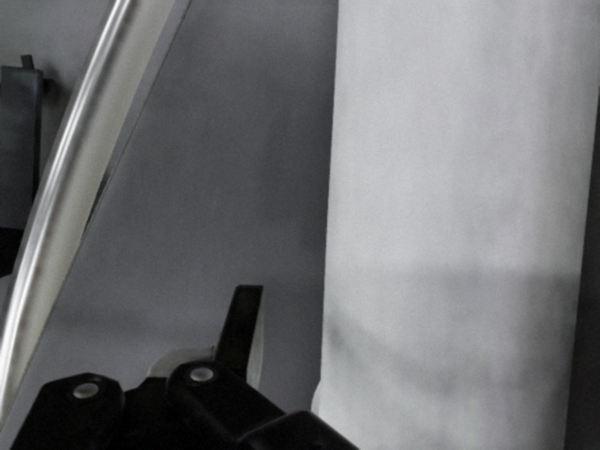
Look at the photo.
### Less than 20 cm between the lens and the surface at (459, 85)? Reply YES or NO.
YES

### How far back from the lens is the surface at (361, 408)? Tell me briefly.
Approximately 14.9 cm.

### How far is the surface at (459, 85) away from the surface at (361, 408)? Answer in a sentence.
My estimate is 7.7 cm.

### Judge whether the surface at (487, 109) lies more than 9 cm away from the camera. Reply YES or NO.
YES

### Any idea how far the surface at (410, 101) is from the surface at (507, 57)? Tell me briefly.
Around 2.1 cm, point to point.

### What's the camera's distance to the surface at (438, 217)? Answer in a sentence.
I'd say 13.5 cm.

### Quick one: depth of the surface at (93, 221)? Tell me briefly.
20.5 cm.

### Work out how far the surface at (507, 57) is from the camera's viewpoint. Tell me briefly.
12.9 cm from the camera.

